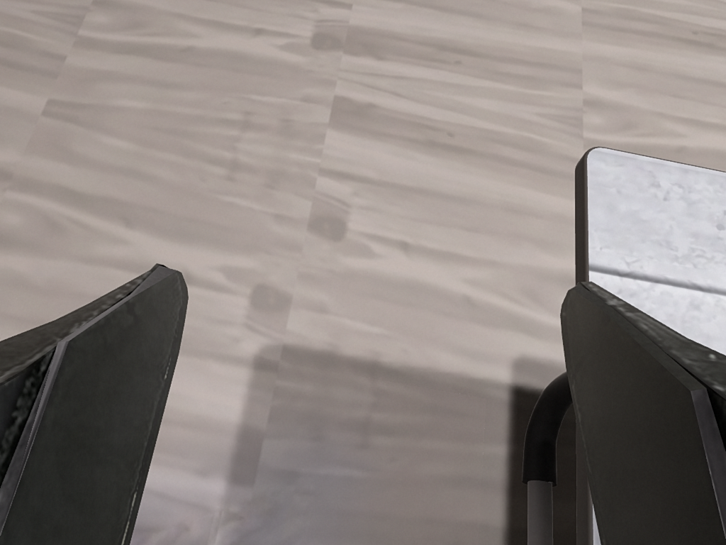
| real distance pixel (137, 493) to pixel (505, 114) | 73.6 centimeters. |
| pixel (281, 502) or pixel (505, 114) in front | Pixel (281, 502). |
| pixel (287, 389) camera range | 61.6 centimeters. |
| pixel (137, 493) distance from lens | 12.8 centimeters. |
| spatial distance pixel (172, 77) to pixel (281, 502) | 47.7 centimeters. |
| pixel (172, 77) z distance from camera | 75.2 centimeters. |
